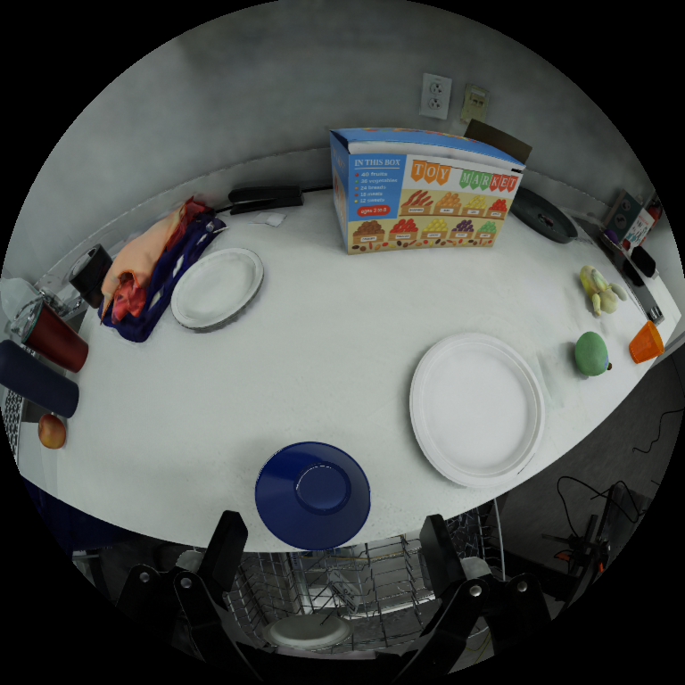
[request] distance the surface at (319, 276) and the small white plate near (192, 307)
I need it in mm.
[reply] 197 millimeters.
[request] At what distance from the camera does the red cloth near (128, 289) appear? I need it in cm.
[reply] 28.5 centimeters.
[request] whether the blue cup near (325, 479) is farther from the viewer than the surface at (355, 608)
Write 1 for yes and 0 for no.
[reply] 0
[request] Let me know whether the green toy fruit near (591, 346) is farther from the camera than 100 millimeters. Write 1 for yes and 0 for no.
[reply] 1
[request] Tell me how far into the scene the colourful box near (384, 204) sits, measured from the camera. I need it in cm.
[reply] 27.8 centimeters.
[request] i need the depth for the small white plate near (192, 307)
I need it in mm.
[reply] 305 millimeters.
